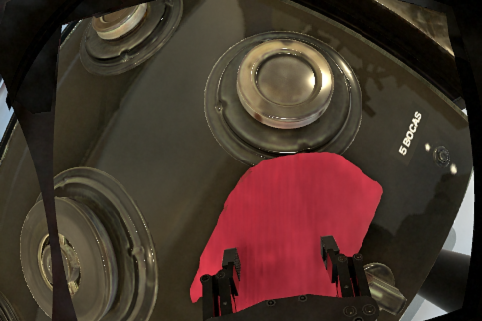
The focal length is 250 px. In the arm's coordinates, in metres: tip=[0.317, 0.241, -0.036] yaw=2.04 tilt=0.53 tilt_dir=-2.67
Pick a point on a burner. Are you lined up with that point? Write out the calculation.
Burner: at (122, 31)
Going straight down, the gripper lands at: (278, 246)
Offset right in the image ≈ -0.134 m
Offset up in the image ≈ 0.237 m
Image right, in the arm's axes = (cos(yaw), sin(yaw)) = (cos(2.04), sin(2.04)) = (-0.452, 0.892)
Image up, in the arm's axes = (-sin(yaw), cos(yaw)) = (-0.892, -0.452)
Move = offset right * image right + offset up * image up = -0.134 * (-0.452, 0.892) + 0.237 * (-0.892, -0.452) = (-0.151, -0.227) m
New position = tip + move = (0.317, 0.241) + (-0.151, -0.227) = (0.166, 0.014) m
Distance to move = sqrt((-0.151)^2 + (-0.227)^2) = 0.273 m
Lined up (within 0.02 m)? 0.273 >= 0.02, so no
